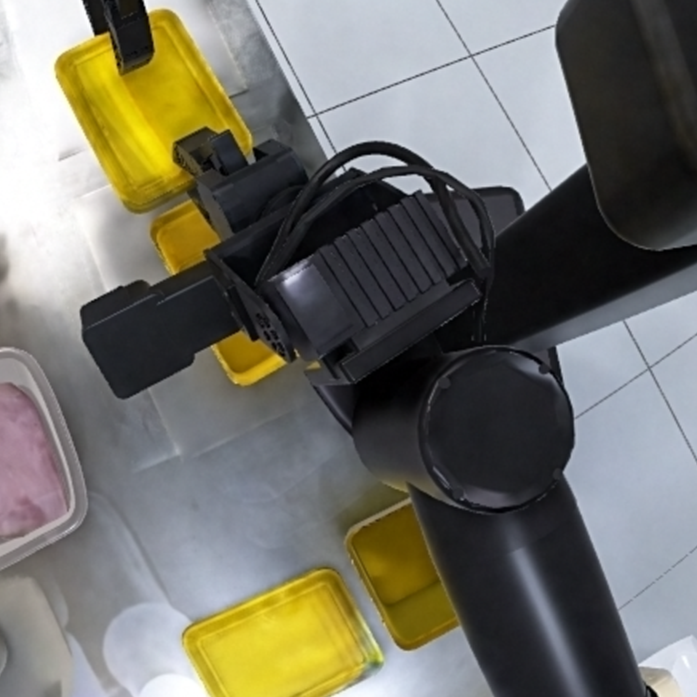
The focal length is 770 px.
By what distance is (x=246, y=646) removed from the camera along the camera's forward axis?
664mm

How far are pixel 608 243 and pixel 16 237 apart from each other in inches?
22.80

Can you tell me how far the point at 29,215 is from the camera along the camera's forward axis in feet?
2.25

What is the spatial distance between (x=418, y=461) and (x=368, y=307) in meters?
0.07

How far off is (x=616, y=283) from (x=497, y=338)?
0.33 metres

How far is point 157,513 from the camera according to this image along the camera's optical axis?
0.67m

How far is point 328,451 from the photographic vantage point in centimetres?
70.9

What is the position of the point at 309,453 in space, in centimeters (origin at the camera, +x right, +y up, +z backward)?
(-3.6, -9.7, -70.5)

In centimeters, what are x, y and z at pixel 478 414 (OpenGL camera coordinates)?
(5.6, -2.9, -33.0)

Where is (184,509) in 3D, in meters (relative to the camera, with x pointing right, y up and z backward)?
(-0.146, -0.147, -0.676)

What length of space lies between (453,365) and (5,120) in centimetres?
57.8

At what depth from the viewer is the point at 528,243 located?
0.92 metres

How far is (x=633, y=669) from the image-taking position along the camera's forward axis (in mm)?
357

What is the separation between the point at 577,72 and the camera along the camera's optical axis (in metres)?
0.42

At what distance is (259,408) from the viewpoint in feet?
2.31

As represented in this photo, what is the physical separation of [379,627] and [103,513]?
26.9 centimetres

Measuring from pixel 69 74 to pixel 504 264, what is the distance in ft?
2.03

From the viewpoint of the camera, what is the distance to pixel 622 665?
1.148 ft
